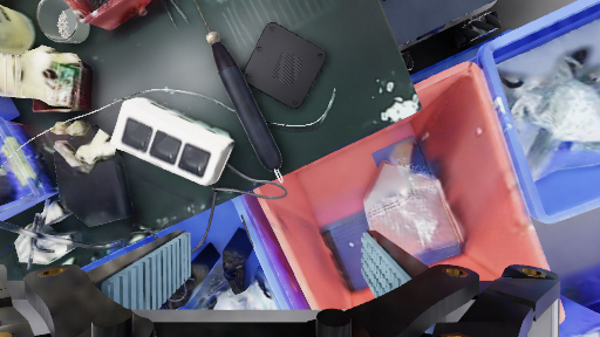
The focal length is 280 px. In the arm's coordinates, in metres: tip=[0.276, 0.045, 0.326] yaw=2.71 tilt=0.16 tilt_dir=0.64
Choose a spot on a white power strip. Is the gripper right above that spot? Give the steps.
White power strip: pixel (193, 158)
Spot straight below the gripper: (307, 163)
Error right in the picture ≈ -0.171 m
Error up in the picture ≈ 0.013 m
Picture right, in the arm's axes = (cos(yaw), sin(yaw)) = (cos(2.71), sin(2.71)) = (-0.908, 0.418)
Picture up, in the arm's axes = (-sin(yaw), cos(yaw)) = (-0.418, -0.908)
Move = error right · picture right + error up · picture up = -0.171 · (-0.908, 0.418) + 0.013 · (-0.418, -0.908) = (0.150, -0.083) m
New position = tip + move = (0.276, 0.045) + (0.150, -0.083) = (0.426, -0.038) m
Distance to move = √(0.150² + (-0.083)²) = 0.171 m
Lined up (within 0.02 m)? 0.171 ≥ 0.02, so no
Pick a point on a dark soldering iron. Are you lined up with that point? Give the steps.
Dark soldering iron: pixel (260, 131)
Spot straight below the gripper: (307, 163)
Error right in the picture ≈ -0.069 m
Error up in the picture ≈ 0.053 m
Picture right, in the arm's axes = (cos(yaw), sin(yaw)) = (cos(2.71), sin(2.71)) = (-0.908, 0.418)
Picture up, in the arm's axes = (-sin(yaw), cos(yaw)) = (-0.418, -0.908)
Move = error right · picture right + error up · picture up = -0.069 · (-0.908, 0.418) + 0.053 · (-0.418, -0.908) = (0.040, -0.077) m
New position = tip + move = (0.276, 0.045) + (0.040, -0.077) = (0.316, -0.032) m
Distance to move = √(0.040² + (-0.077)²) = 0.087 m
Lined up (within 0.02 m)? 0.087 ≥ 0.02, so no
